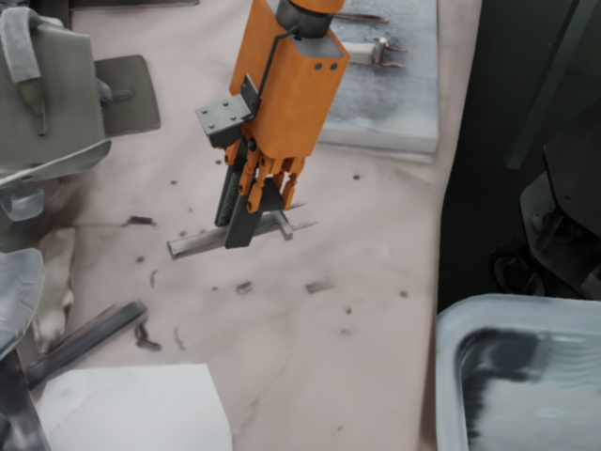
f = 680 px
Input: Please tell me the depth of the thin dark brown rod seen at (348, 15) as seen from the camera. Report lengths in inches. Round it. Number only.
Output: 32
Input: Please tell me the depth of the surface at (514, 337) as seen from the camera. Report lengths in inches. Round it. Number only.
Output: 28
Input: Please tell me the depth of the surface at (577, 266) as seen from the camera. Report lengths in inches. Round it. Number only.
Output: 49
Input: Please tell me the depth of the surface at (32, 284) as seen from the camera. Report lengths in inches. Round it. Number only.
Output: 21
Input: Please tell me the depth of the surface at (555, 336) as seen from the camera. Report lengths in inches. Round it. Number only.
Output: 28
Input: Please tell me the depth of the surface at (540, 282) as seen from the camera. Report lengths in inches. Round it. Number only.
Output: 55
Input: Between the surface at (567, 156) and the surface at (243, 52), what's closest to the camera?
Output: surface at (243, 52)
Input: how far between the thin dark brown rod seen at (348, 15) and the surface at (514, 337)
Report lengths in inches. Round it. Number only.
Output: 16
